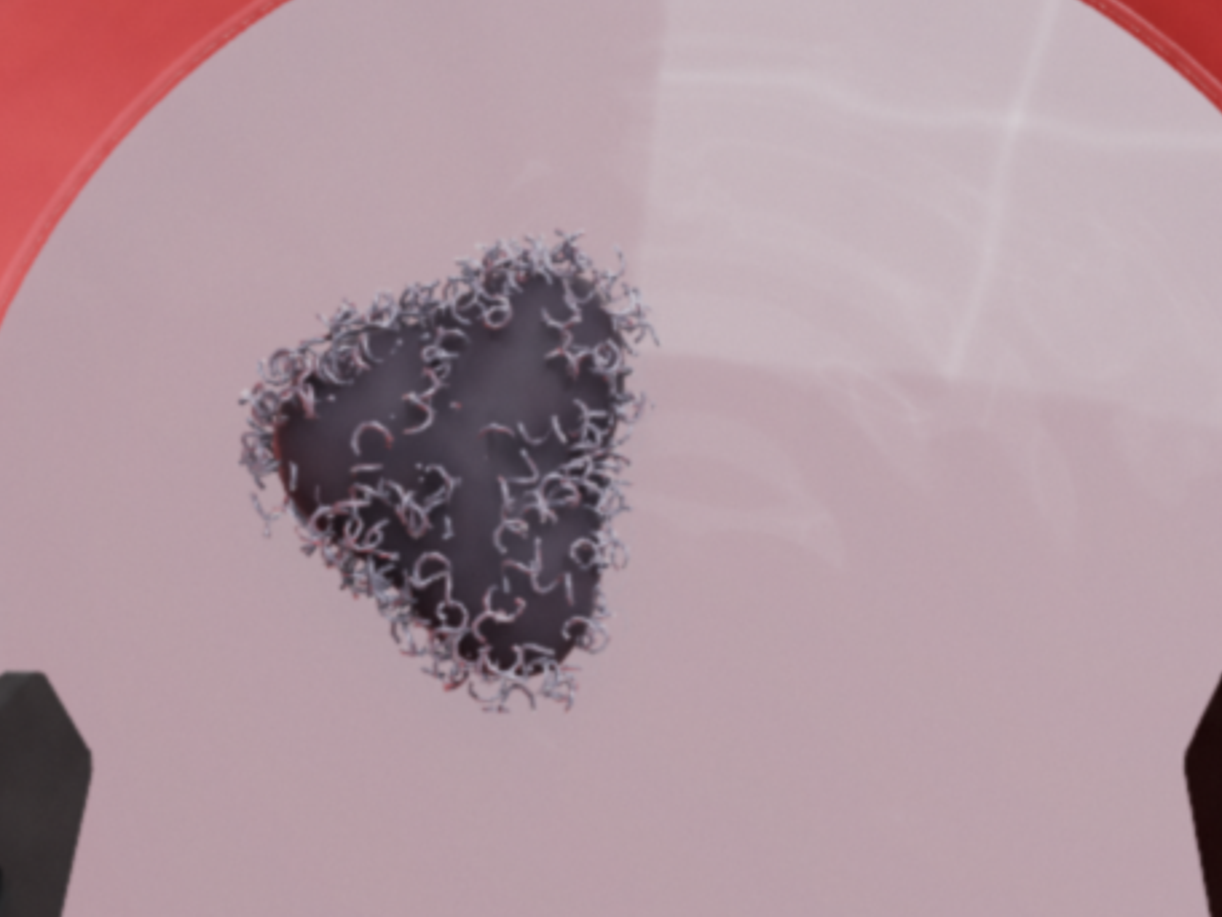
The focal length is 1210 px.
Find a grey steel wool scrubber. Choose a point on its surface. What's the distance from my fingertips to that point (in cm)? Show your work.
Where the fingertips would meet: pixel (636, 712), depth ≈ 10.6 cm
Grey steel wool scrubber: pixel (478, 481), depth ≈ 19.6 cm
Forward = object depth - fingertip depth = 19.6 - 10.6 = 9.0 cm
Right of the fingertips ≈ -3.0 cm
Down from the fingertips ≈ -2.0 cm
Total distance = sqrt(forward^2 + right^2 + down^2) = sqrt(9.0^2 + (-3.0)^2 + (-2.0)^2) = 9.7 cm
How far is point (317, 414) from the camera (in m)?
0.199
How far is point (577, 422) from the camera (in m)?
0.206
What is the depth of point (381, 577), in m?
0.202
